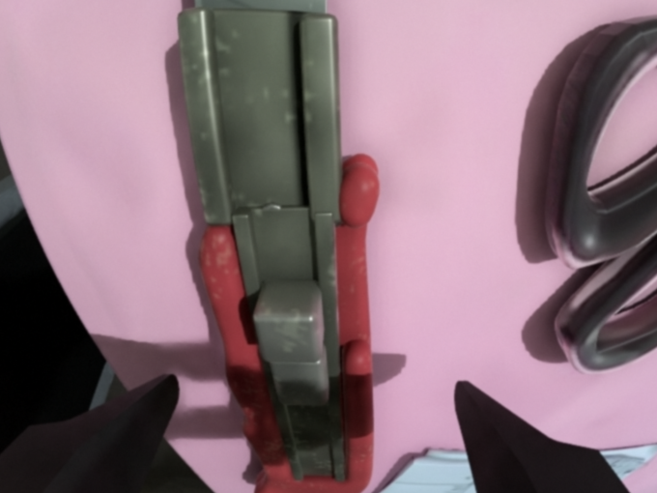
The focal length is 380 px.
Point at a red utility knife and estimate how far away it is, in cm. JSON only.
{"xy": [254, 187], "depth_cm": 5.7}
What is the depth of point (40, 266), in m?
0.220
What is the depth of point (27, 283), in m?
0.201
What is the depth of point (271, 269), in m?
0.063
